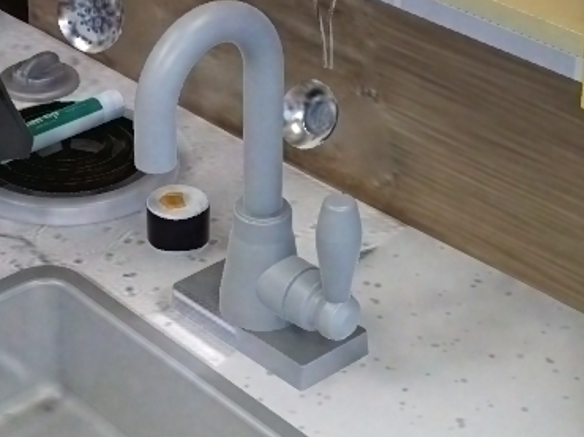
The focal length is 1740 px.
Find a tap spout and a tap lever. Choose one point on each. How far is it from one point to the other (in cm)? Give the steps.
Tap spout: pixel (152, 98), depth ≈ 76.8 cm
Tap lever: pixel (336, 246), depth ≈ 80.8 cm
Difference in the image plane ≈ 11.0 cm
Depth difference = 80.8 - 76.8 = 4.0 cm
Distance = sqrt(difference in the image plane^2 + depth difference^2) = sqrt(11.0^2 + 4.0^2) = 11.7 cm
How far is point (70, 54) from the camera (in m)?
1.182
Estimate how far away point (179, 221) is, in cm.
94.0
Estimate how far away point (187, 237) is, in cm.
94.5
